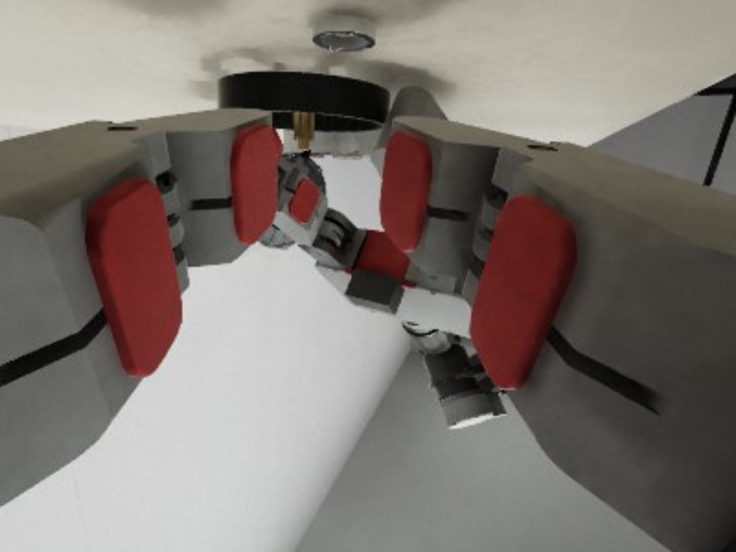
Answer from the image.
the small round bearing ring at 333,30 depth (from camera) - 5.0 in
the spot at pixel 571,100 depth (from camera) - 9.5 in
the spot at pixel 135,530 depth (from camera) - 34.9 in
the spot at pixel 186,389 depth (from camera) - 40.0 in
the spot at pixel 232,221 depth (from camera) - 4.0 in
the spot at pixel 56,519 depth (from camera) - 26.9 in
